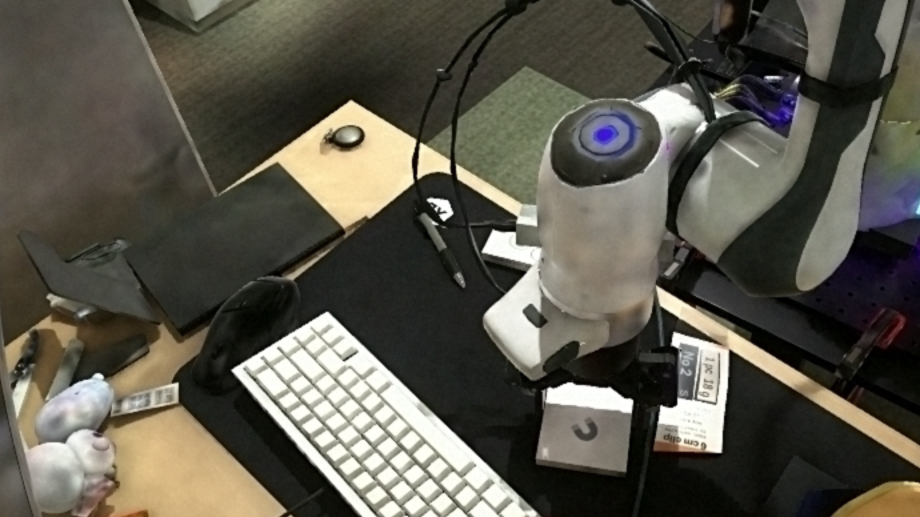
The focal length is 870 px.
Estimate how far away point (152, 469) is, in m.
0.83
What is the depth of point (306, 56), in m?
2.45
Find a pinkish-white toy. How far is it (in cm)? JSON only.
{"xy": [79, 479], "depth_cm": 78.2}
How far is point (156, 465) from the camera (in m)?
0.84
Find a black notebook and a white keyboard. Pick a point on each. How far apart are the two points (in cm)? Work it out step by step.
Black notebook: at (240, 231), depth ≈ 100.0 cm
White keyboard: at (335, 388), depth ≈ 84.0 cm
Gap in the image plane ≈ 21.1 cm
Depth gap = 100.0 - 84.0 = 16.0 cm
Total distance = sqrt(gap in the image plane^2 + depth gap^2) = sqrt(21.1^2 + 16.0^2) = 26.5 cm
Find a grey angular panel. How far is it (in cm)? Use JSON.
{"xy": [98, 269], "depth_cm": 97.7}
